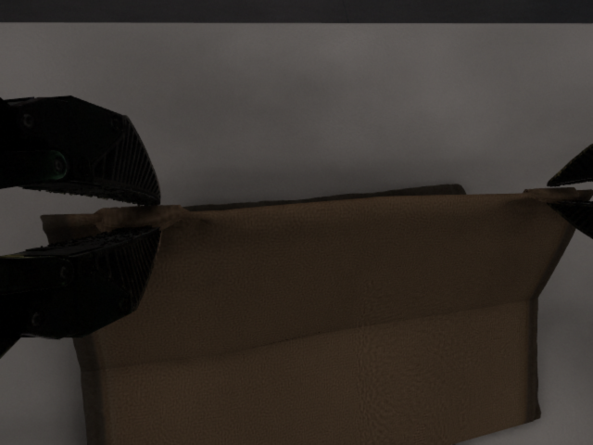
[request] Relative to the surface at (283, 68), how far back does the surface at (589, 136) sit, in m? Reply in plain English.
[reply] About 0.084 metres.
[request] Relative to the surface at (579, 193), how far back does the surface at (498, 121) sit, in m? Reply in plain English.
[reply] About 0.153 metres.
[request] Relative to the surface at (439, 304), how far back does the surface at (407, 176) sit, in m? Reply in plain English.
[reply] About 0.084 metres.
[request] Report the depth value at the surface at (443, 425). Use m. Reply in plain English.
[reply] It's roughly 0.322 metres from the lens.
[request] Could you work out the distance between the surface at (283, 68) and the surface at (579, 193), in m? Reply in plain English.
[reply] Approximately 0.256 metres.
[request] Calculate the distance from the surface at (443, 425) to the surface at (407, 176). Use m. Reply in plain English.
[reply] The distance is about 0.207 metres.
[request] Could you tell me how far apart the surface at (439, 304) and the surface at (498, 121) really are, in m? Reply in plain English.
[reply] Roughly 0.235 metres in a straight line.
